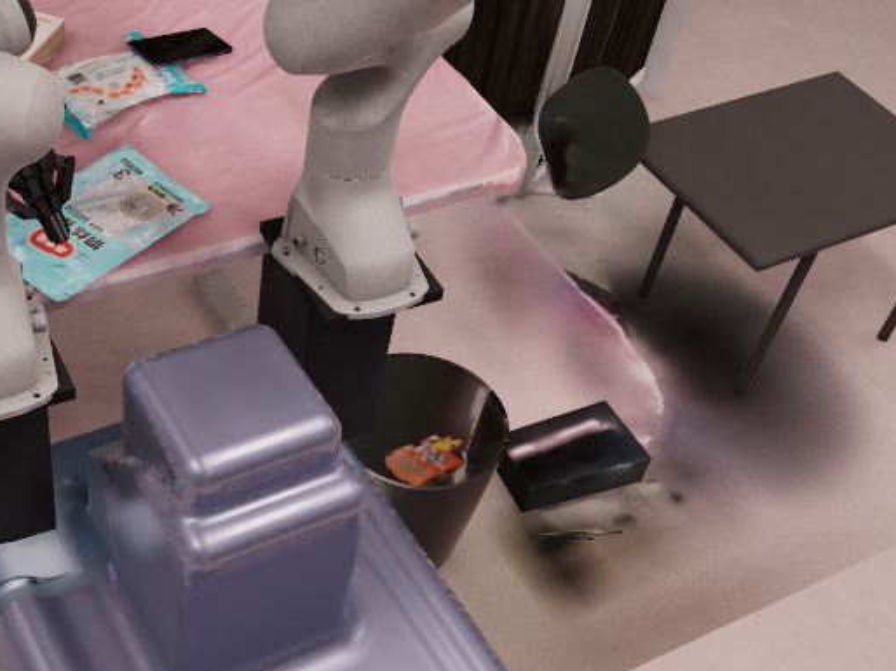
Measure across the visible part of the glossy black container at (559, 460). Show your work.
Actual span ≈ 26.8 cm
Edges: (502, 479), (634, 437)
Span in pixels = sqrt((634 - 502)^2 + (479 - 437)^2) = 139 px
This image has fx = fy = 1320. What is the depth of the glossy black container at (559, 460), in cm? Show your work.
Depth = focal length * actual span / span in pixels = 1320 * 26.8 / 139 = 254.5 cm
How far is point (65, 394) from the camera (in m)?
1.54
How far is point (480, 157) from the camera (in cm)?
192.5
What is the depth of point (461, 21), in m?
1.51
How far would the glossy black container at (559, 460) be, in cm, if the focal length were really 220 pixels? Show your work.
Depth = focal length * actual span / span in pixels = 220 * 26.8 / 139 = 42.4 cm
